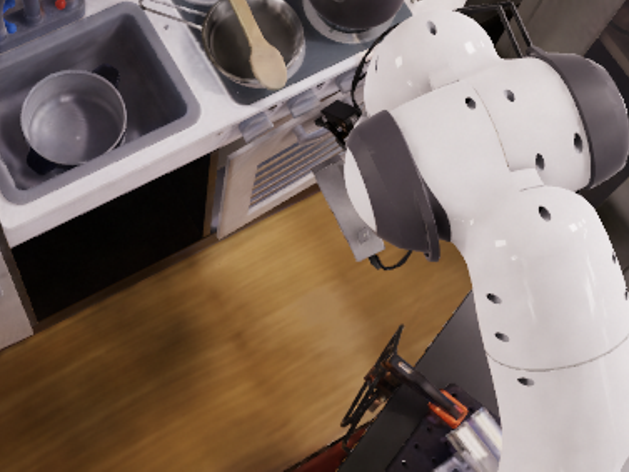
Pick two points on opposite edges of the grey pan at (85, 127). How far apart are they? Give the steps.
Physical span ≈ 12.6 cm
Opposite edges: (21, 129), (126, 111)
Apparent span = sqrt((126 - 21)^2 + (129 - 111)^2) = 107 px
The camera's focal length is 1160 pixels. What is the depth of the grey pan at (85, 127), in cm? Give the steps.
Distance = focal length * physical span / apparent span = 1160 * 12.6 / 107 = 136.6 cm
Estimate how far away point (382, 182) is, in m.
0.843
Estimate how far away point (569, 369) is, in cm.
80.6
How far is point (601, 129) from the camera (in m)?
0.845
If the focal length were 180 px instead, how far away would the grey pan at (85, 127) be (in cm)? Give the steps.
Distance = focal length * physical span / apparent span = 180 * 12.6 / 107 = 21.2 cm
